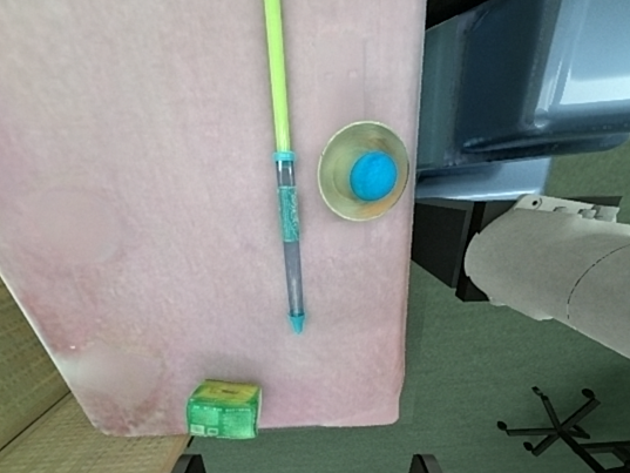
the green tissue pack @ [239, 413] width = 5.3 inches.
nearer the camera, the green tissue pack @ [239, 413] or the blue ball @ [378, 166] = The blue ball.
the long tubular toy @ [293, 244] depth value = 13.1 inches.
